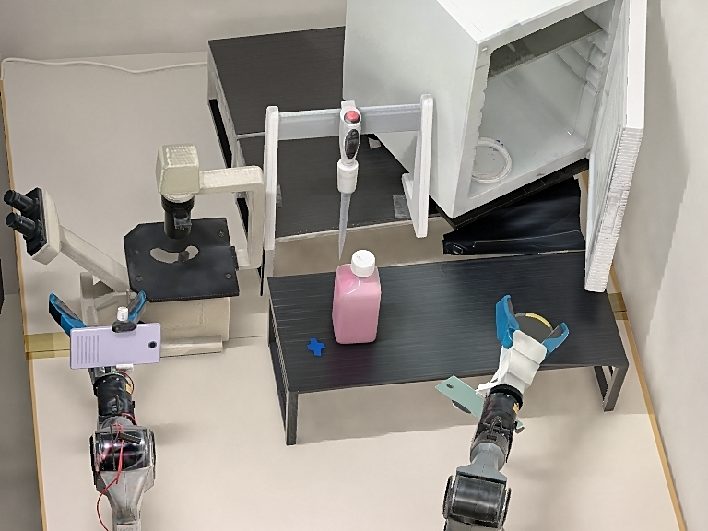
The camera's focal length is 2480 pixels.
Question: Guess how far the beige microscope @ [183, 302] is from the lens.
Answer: I'd estimate 438cm.

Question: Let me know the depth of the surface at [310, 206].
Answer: The surface at [310, 206] sits about 449cm away.

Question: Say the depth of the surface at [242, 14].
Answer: I'd say 490cm.

